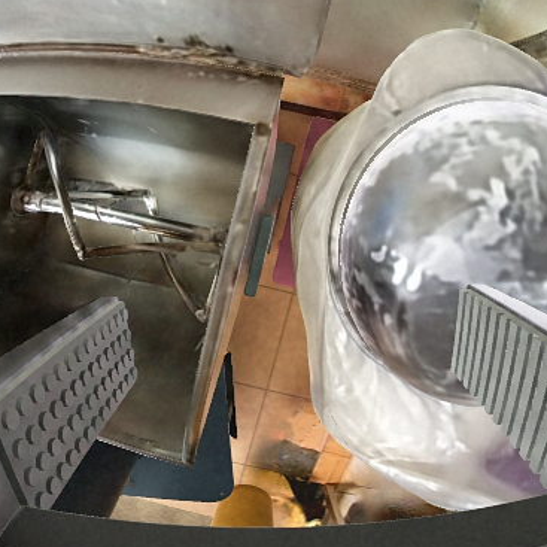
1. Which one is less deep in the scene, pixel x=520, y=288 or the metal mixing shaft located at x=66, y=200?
Pixel x=520, y=288
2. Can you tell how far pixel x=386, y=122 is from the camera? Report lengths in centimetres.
18.9 cm
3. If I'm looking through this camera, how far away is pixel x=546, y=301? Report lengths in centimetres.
13.8 cm
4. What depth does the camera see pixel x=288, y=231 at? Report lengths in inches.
26.4 in
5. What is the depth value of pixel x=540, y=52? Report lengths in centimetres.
24.1 cm
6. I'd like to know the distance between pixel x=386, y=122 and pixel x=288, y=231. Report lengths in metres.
0.481 m
